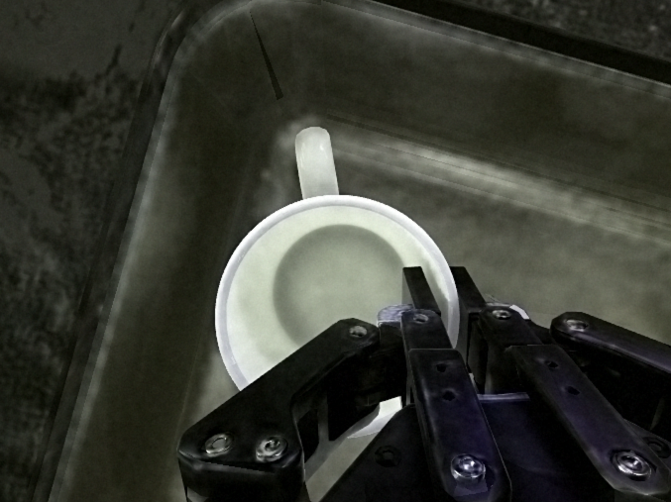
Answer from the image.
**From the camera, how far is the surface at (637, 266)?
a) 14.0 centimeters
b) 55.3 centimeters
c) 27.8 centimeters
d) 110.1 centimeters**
c) 27.8 centimeters

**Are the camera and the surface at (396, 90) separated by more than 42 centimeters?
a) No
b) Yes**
a) No

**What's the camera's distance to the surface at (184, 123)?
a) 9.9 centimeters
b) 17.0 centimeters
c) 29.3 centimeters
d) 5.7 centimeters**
b) 17.0 centimeters

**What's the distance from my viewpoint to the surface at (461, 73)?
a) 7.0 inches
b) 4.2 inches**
a) 7.0 inches

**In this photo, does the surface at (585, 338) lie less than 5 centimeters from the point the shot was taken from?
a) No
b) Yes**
a) No

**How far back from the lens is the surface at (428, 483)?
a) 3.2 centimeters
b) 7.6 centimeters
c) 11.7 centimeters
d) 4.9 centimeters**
b) 7.6 centimeters

